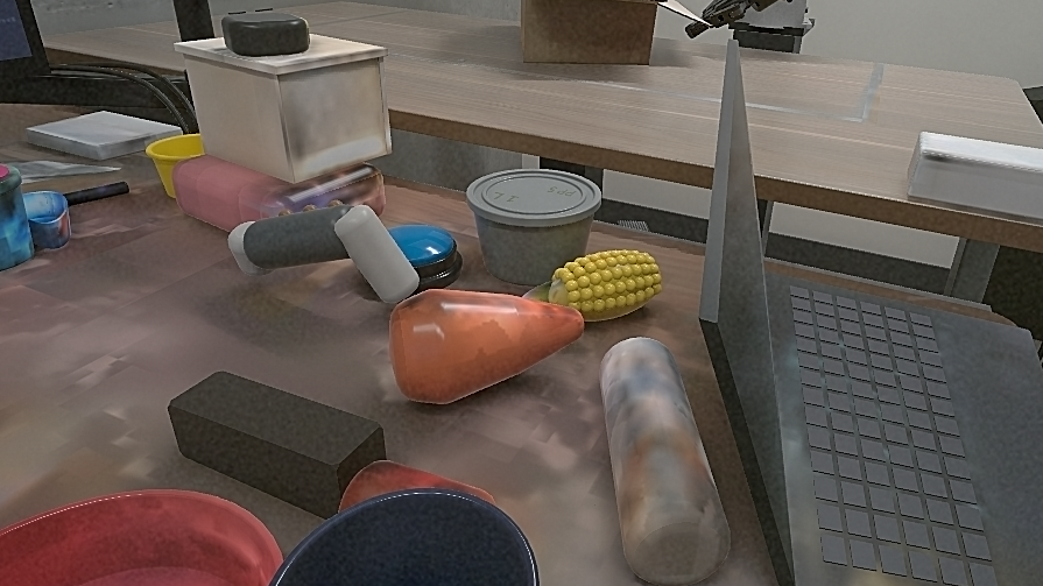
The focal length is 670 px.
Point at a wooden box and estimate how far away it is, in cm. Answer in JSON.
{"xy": [337, 80], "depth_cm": 63.2}
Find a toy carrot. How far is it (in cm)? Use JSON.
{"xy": [465, 344], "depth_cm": 41.0}
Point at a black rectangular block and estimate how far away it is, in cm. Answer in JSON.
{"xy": [311, 445], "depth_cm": 34.7}
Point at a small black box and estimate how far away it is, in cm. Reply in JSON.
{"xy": [274, 27], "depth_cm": 59.1}
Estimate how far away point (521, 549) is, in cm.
22.9
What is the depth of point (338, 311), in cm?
53.9
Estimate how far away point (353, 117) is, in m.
0.659
